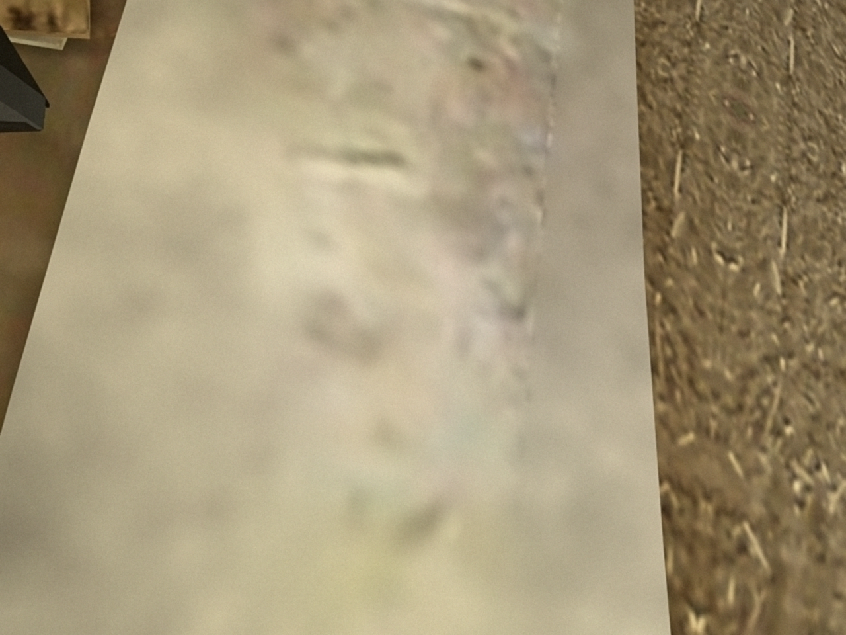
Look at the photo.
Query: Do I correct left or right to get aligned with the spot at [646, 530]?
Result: Should be right.
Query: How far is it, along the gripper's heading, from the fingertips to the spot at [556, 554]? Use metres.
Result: 0.058 metres more.
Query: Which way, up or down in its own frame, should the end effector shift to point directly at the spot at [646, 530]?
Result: Move down.
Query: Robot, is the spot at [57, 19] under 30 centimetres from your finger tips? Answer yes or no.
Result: Yes.
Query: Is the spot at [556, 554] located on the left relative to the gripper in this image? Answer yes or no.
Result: No.
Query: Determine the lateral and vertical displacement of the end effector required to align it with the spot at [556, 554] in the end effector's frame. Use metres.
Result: Shift 0.112 metres right and 0.037 metres down.
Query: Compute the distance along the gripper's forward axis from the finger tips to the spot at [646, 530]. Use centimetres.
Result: About 6.9 centimetres, forward only.
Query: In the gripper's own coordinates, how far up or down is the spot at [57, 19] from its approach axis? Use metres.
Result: Shift 0.126 metres up.
